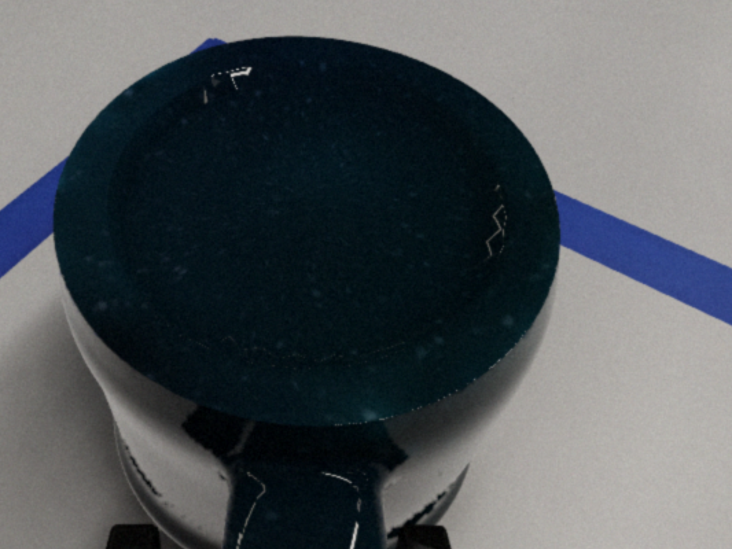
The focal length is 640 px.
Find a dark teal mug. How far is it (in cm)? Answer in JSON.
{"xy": [258, 264], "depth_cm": 11.4}
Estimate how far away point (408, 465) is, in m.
0.100
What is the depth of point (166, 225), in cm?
12.2
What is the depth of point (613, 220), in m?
0.232
